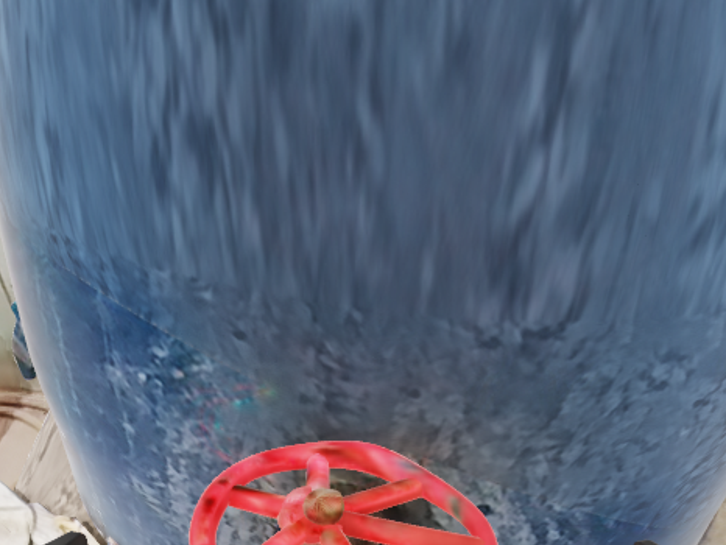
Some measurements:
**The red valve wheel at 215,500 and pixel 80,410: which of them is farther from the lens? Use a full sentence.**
Of the red valve wheel at 215,500 and pixel 80,410, the one with the larger depth is pixel 80,410.

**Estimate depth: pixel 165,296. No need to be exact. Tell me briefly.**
The camera's distance to pixel 165,296 comes out to 0.21 m.

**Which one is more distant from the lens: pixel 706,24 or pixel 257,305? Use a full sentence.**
When pixel 706,24 and pixel 257,305 are compared by camera distance, the farther is pixel 257,305.

